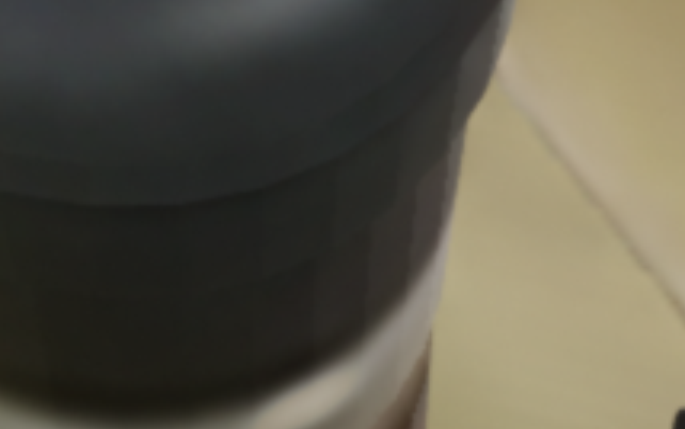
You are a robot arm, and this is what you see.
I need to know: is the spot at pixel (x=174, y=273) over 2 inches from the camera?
Yep
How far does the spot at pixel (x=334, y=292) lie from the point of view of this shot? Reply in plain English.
Maybe 3.6 inches.
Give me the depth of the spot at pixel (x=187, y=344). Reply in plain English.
3.4 inches, roughly.
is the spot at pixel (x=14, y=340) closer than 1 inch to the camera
Nope
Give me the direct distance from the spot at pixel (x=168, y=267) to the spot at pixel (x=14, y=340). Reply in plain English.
My estimate is 0.5 inches.
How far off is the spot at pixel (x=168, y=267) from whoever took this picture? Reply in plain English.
Roughly 3.1 inches.
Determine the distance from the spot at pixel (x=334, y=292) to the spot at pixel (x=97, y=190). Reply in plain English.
0.8 inches
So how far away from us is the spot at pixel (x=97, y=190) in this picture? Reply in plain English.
It's about 2.9 inches away.
